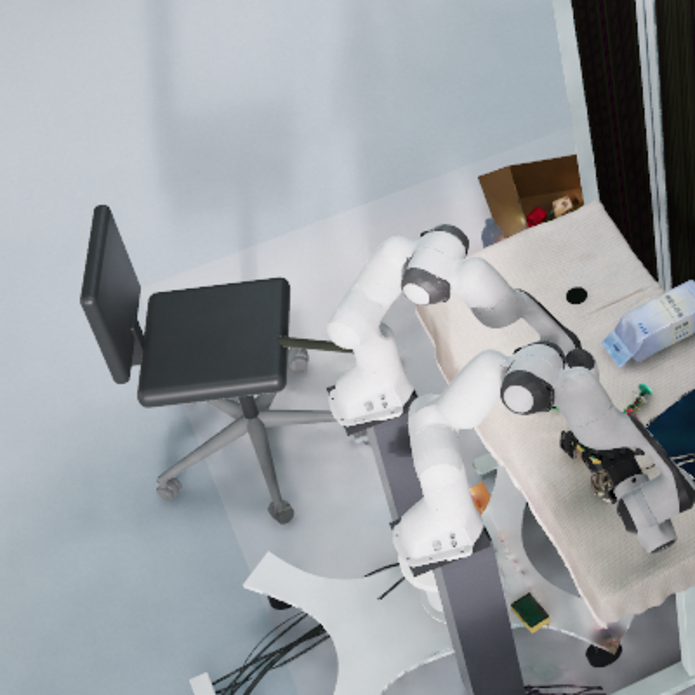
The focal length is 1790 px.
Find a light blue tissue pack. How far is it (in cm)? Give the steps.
Position in the image: (659, 320)
Edges: (645, 302), (668, 345)
Size in the image = √((668 - 645)² + (345 - 302)²) = 49 px
Actual size ≈ 12.9 cm
Depth = focal length × actual size / size in the image = 1790 × 12.9 / 49 = 471.2 cm
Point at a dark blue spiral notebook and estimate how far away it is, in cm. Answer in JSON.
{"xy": [683, 419], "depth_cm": 454.0}
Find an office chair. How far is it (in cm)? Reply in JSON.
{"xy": [193, 365], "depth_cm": 522.9}
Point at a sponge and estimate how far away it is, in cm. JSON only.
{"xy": [529, 615], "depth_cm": 487.5}
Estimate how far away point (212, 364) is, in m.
5.22
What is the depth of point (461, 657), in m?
4.74
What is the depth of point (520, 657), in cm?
501.9
